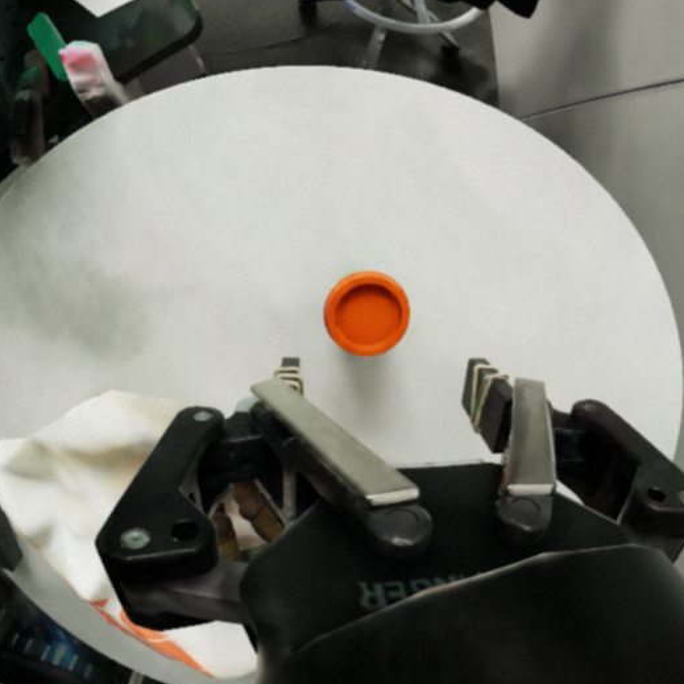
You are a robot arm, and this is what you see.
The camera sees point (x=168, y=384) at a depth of thirty-one centimetres.
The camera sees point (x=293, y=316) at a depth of thirty centimetres.
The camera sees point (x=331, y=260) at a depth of twenty-nine centimetres.
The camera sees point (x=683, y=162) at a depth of fifty-three centimetres.
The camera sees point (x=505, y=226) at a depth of twenty-eight centimetres.
